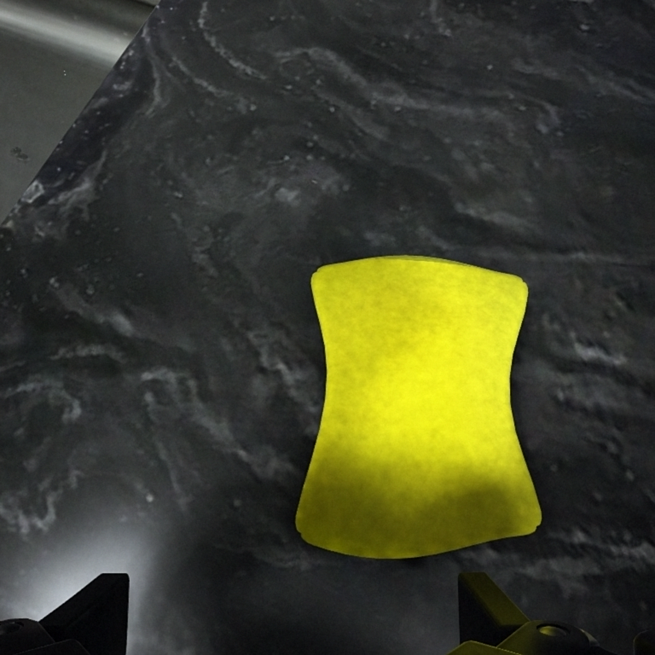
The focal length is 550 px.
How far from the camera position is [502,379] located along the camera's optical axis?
17.9 centimetres

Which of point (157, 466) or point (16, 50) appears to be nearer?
point (157, 466)

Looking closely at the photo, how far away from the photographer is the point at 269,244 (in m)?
0.230

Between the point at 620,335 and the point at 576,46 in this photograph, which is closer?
the point at 620,335

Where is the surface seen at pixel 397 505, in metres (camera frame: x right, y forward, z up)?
(0.022, 0.172, -0.056)

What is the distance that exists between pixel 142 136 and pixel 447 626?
0.768ft

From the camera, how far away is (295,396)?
208 millimetres

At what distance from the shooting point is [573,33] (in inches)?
10.64

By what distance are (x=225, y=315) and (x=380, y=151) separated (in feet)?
0.336

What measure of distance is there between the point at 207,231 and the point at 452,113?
0.125 m

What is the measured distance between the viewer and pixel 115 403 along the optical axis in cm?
20.7

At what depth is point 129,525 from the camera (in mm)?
193

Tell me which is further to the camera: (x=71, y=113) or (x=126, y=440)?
(x=71, y=113)

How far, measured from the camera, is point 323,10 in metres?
0.275

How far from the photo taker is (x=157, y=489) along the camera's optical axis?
0.197 meters

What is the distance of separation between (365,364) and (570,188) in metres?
0.133

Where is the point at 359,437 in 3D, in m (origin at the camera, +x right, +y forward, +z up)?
(0.010, 0.174, -0.035)

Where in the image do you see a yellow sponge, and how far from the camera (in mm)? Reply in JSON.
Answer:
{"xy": [434, 392], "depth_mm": 177}
